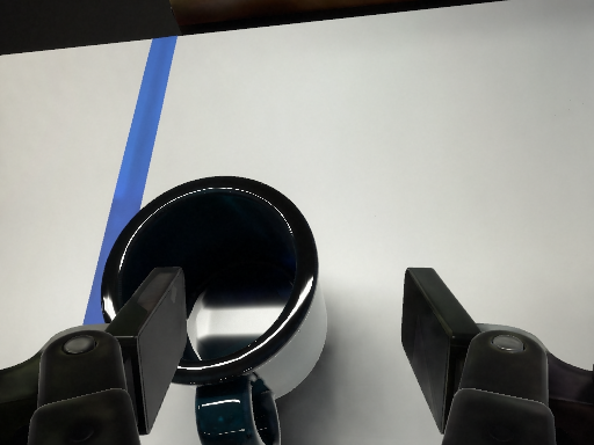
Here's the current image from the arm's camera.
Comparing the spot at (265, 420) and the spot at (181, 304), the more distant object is the spot at (265, 420).
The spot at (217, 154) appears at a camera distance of 38.7 centimeters.
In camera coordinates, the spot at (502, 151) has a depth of 35.0 centimeters.
